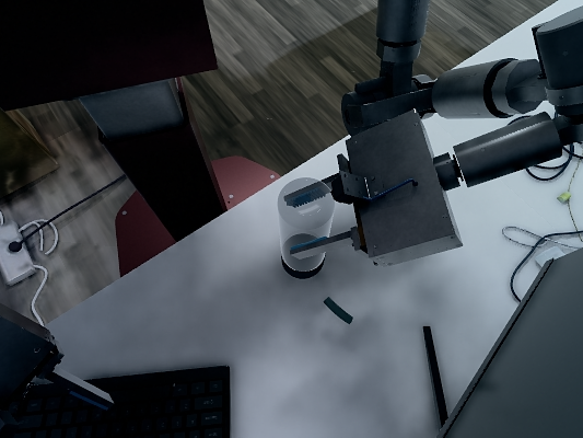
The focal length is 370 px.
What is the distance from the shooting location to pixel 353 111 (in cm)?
49.3

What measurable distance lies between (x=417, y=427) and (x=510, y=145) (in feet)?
1.278

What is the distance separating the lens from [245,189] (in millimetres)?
1152

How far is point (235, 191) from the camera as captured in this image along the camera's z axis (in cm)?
115.0

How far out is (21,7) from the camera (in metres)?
0.360

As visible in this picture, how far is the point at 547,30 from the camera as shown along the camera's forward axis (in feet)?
0.936

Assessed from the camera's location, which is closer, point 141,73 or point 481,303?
point 141,73

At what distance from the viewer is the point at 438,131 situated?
0.713 m

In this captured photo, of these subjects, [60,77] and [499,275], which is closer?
[60,77]

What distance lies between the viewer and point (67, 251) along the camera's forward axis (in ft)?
4.622

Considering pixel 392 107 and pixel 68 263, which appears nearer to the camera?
pixel 392 107

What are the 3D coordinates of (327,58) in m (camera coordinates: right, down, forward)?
(0.180, -0.792, 1.836)

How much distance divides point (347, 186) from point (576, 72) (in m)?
0.203

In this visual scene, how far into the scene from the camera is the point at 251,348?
545 millimetres

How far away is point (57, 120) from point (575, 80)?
1900 mm

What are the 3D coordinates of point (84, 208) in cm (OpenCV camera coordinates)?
(-81.2, -4.0, 148.5)

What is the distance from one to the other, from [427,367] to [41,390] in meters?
0.536
